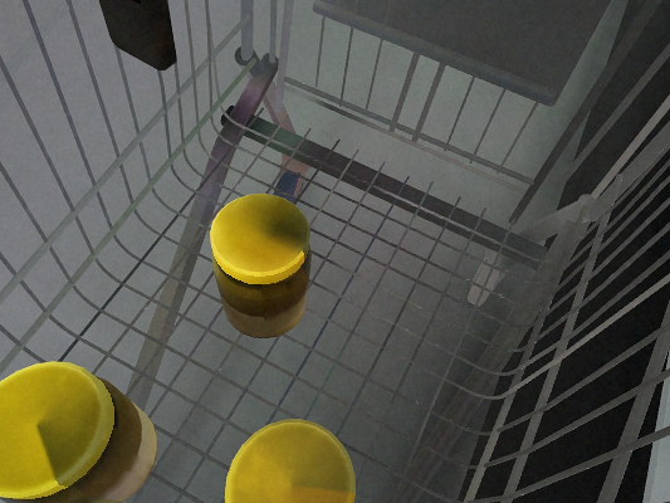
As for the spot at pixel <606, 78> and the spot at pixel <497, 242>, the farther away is the spot at pixel <497, 242>.
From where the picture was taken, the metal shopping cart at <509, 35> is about 36 cm away.
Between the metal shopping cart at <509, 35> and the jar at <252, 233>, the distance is 26 cm.
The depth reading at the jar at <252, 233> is 30 cm.
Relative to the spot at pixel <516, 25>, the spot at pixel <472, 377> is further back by 9 cm.
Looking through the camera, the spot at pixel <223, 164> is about 48 cm away.
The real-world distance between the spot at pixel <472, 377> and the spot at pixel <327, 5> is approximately 37 cm.
